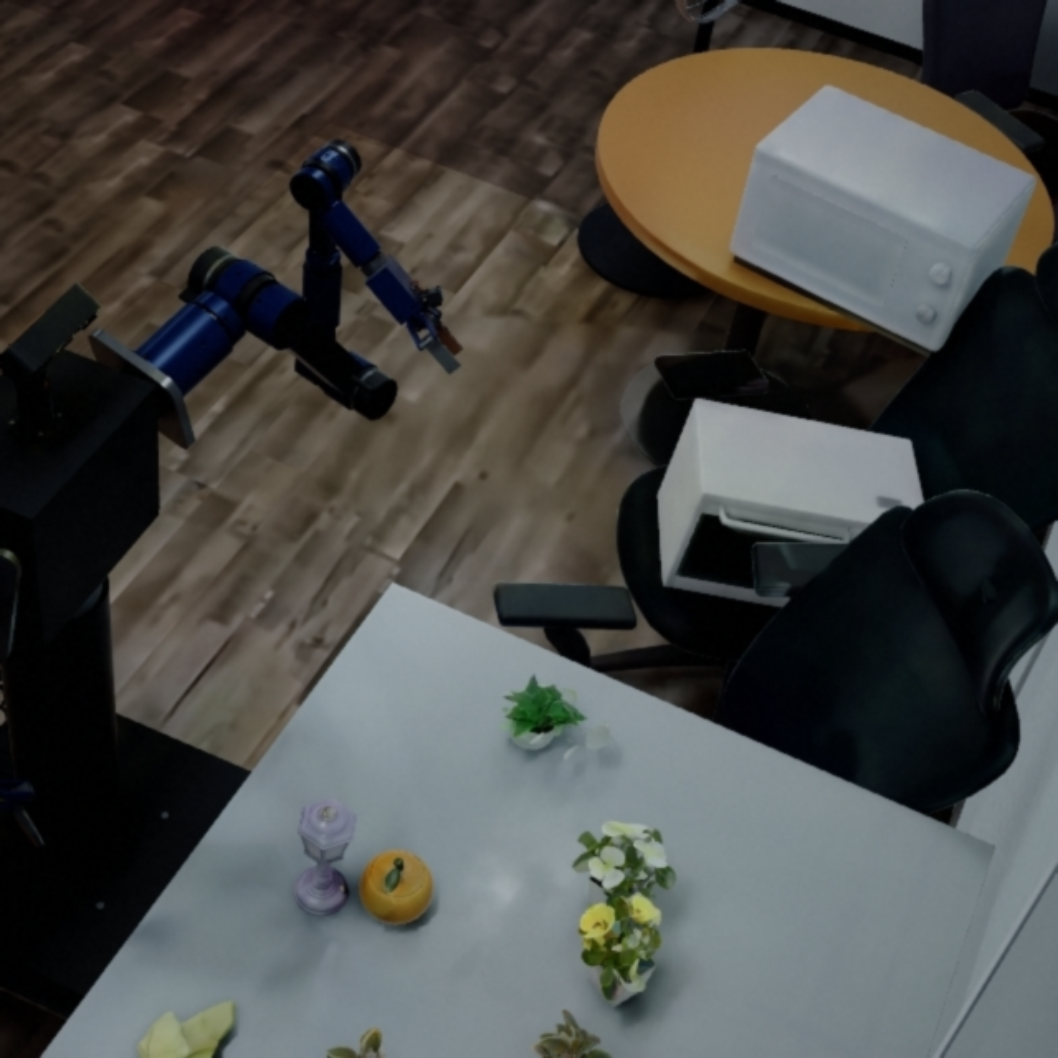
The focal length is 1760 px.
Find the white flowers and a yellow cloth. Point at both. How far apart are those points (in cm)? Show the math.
White flowers: pixel (620, 845), depth ≈ 237.9 cm
Yellow cloth: pixel (209, 1029), depth ≈ 223.1 cm
Offset across the image ≈ 56.7 cm
Depth offset = 237.9 - 223.1 = 14.8 cm
Straight-line distance = √(offset across the image² + depth offset²) = √(56.7² + 14.8²) = 58.6 cm
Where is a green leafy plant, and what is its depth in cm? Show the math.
Pixel: (528, 731)
Edge pixels: (525, 687), (552, 737)
Size in the image = √((552 - 525)² + (737 - 687)²) = 57 px
Real size ≈ 8.6 cm
Depth = focal length × real size / size in the image = 1760 × 8.6 / 57 = 265.5 cm
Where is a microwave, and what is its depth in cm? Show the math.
Pixel: (834, 237)
Edge pixels: (833, 310), (916, 124)
Size in the image = √((916 - 833)² + (310 - 124)²) = 204 px
Real size ≈ 40.6 cm
Depth = focal length × real size / size in the image = 1760 × 40.6 / 204 = 350.3 cm
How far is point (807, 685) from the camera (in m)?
2.945
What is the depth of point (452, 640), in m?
2.771
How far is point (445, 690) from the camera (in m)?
2.699
